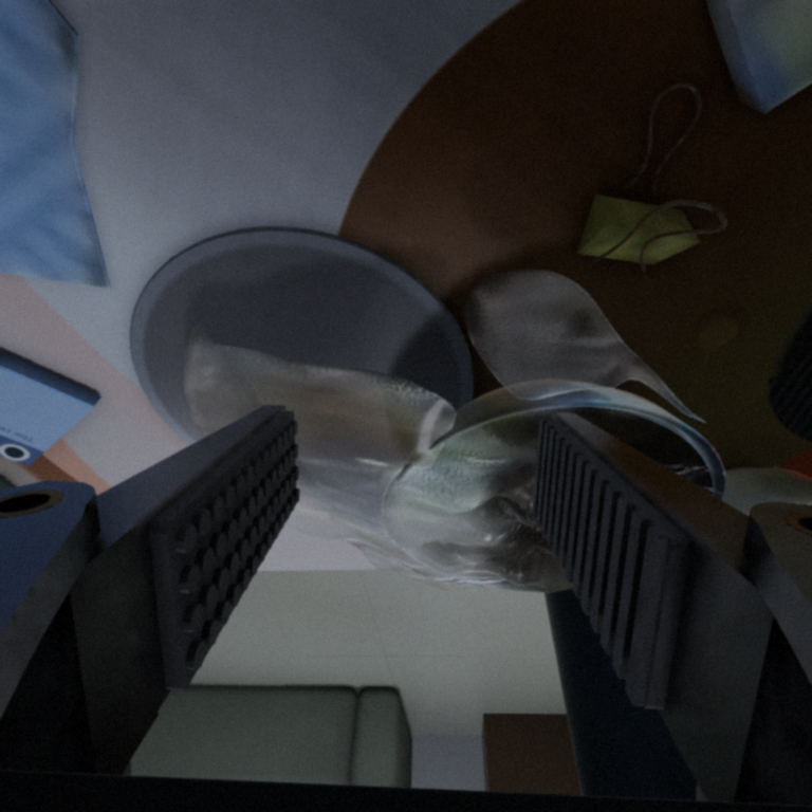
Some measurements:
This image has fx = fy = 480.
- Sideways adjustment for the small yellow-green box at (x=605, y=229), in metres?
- Best guess: 0.074 meters to the right.
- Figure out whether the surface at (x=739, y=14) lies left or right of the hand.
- For the surface at (x=739, y=14), it's right.
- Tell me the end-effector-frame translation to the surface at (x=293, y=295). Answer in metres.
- It's 0.061 meters to the left, 0.036 meters up and 0.136 meters forward.
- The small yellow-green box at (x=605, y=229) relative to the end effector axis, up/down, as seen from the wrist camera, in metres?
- A correction of 0.061 meters up.
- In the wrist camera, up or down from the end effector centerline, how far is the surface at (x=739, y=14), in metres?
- Just 0.120 meters up.
